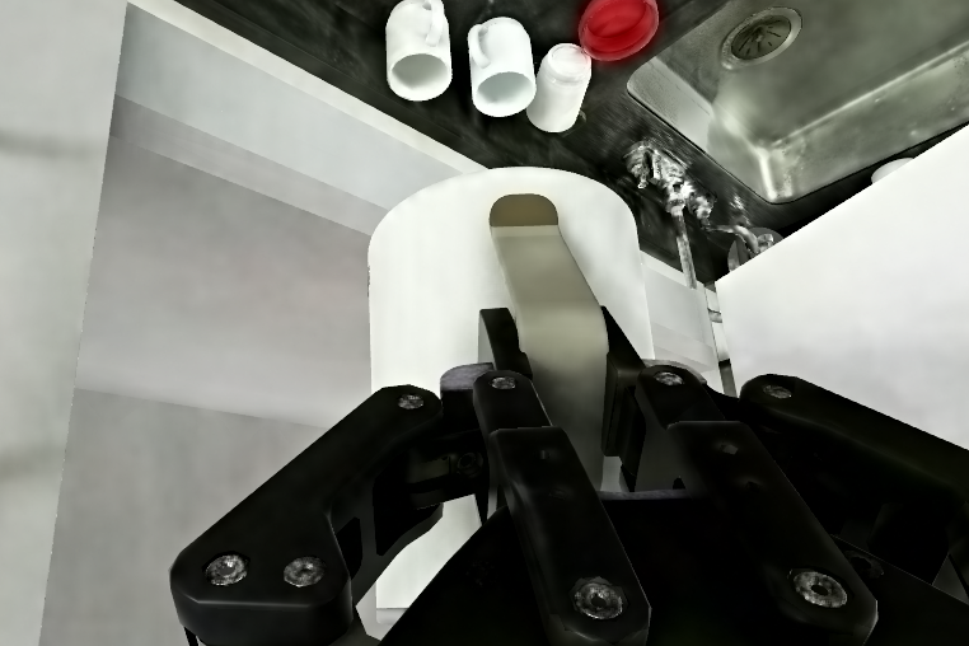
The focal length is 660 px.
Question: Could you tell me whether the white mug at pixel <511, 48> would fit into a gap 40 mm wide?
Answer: nope

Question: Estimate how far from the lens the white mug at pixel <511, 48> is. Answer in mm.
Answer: 786

